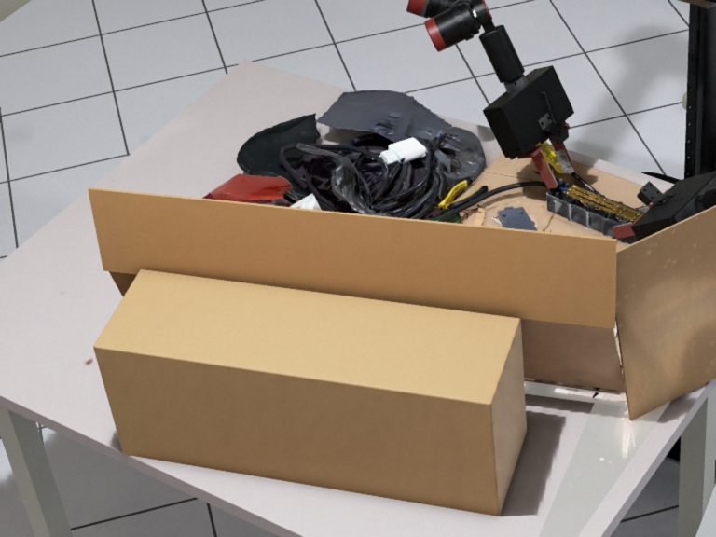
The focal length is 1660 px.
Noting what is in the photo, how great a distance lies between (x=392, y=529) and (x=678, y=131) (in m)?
2.184

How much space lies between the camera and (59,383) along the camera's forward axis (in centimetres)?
252.6

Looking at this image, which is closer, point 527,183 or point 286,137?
point 527,183

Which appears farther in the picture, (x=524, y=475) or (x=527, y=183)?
(x=527, y=183)

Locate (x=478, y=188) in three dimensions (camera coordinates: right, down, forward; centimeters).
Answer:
(20.1, -13.3, 275.4)

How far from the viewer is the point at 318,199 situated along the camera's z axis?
9.142ft

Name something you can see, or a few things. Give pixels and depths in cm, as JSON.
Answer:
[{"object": "cardboard carton", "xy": [358, 418], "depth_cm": 218.8}, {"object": "red plastic packaging", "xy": [257, 191], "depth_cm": 272.2}, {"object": "white phone charger plug", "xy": [413, 149], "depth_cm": 280.5}]

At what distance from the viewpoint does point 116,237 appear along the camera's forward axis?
236.0cm

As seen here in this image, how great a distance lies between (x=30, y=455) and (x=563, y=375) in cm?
96.0

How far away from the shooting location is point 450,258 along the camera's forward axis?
2210mm

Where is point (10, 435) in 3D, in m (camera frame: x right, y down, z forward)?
(-0.579, 0.279, 2.759)

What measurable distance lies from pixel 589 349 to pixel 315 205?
0.592 metres

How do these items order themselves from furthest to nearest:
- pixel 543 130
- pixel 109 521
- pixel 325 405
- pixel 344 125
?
pixel 109 521 → pixel 344 125 → pixel 543 130 → pixel 325 405

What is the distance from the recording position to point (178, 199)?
229.0 cm

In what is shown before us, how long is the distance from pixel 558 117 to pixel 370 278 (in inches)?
22.06

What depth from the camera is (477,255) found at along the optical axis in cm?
219.4

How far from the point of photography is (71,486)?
11.273 feet

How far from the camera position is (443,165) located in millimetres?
2785
